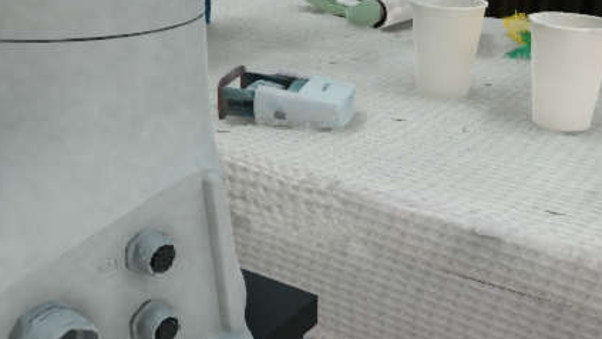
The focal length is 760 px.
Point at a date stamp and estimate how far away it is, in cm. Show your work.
Position in the image: (309, 91)
Endpoints: (217, 91), (354, 105)
Apparent size = sqrt((354 - 217)^2 + (105 - 91)^2) = 138 px
Real size ≈ 11.3 cm
Depth = focal length * real size / apparent size = 760 * 11.3 / 138 = 62.2 cm
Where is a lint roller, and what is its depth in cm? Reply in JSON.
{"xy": [390, 9], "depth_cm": 97.8}
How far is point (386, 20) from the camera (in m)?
0.976
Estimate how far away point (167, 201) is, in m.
0.283
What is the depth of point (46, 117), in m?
0.257
